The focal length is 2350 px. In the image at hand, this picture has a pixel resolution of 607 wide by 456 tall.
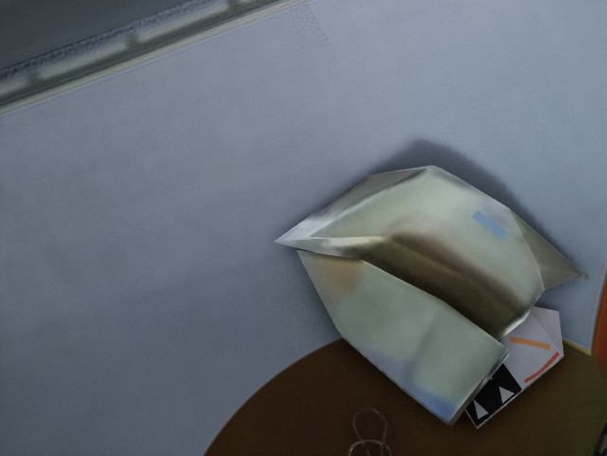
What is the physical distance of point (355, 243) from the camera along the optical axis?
4.225 feet

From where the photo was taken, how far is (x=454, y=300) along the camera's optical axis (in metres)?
1.28

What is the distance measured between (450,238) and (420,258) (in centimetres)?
2.0

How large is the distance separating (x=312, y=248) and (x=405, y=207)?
63 mm

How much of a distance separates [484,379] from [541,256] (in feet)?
0.24

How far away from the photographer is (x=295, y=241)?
130.0cm

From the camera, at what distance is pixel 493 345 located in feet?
4.13

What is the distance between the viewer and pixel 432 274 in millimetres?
1281

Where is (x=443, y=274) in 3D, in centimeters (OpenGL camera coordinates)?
(7.6, -2.5, -127.8)

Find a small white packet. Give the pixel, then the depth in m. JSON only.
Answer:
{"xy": [531, 350], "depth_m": 1.276}

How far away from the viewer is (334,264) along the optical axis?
127.4cm

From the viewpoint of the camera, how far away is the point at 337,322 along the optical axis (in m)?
1.27

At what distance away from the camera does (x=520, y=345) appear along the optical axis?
1277mm

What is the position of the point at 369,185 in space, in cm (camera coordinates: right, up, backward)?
(3.6, 2.4, -129.4)

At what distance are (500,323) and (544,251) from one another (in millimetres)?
45
